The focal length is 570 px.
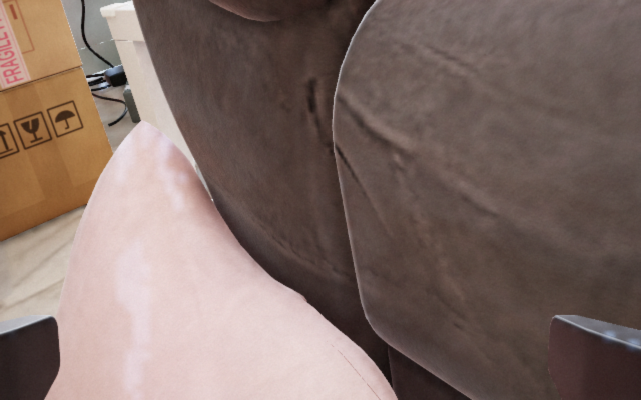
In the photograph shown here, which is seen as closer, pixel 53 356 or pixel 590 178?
pixel 53 356

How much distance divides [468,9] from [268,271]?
0.281 meters

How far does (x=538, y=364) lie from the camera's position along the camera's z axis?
24.4cm

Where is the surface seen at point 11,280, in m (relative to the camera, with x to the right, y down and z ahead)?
(-0.494, 0.129, 0.915)

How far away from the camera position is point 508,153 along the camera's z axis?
0.217 m

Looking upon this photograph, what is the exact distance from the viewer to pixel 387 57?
0.856 ft

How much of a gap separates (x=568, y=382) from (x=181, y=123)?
414 mm

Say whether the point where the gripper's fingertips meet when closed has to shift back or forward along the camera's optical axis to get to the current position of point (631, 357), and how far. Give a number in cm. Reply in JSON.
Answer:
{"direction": "back", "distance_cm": 2.5}

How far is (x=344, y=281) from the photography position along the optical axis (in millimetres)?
377

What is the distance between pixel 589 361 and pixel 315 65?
0.790 ft

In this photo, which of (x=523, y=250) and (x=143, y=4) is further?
(x=143, y=4)

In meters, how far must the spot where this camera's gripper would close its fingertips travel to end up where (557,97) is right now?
0.149

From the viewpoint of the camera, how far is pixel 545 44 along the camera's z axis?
0.212m

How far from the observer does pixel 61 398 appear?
17.39 inches

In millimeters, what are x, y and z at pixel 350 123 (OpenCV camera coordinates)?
(14, -37, 277)

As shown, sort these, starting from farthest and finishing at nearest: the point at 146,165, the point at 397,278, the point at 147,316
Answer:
the point at 146,165
the point at 147,316
the point at 397,278

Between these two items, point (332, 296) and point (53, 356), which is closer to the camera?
point (53, 356)

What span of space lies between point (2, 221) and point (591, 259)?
1.045 meters

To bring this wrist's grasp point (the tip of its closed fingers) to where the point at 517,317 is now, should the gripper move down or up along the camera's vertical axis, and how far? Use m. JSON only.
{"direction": "down", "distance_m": 0.023}

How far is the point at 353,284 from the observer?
0.376m

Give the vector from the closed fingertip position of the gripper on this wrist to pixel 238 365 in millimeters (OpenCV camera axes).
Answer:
(-40, 62, 202)

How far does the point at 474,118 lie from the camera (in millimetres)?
227

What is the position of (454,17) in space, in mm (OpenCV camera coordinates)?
(57, -78, 243)

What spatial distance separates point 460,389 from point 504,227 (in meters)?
0.124

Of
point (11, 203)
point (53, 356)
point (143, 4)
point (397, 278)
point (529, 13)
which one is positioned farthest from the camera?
point (11, 203)

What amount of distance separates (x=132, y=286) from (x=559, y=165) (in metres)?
0.323

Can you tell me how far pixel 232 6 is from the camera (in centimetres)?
30.5
